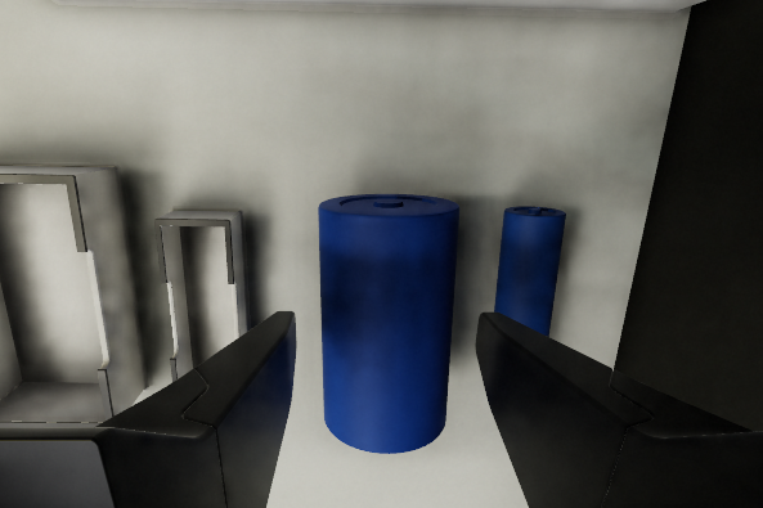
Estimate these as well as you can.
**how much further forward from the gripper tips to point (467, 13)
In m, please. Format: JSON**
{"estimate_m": 0.032}

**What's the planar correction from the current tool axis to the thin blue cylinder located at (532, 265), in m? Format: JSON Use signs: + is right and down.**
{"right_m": 0.037, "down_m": -0.013}

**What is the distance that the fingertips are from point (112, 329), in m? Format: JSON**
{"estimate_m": 0.071}

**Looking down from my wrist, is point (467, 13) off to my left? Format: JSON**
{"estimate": false}

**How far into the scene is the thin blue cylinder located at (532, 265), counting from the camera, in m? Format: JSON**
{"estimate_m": 0.118}

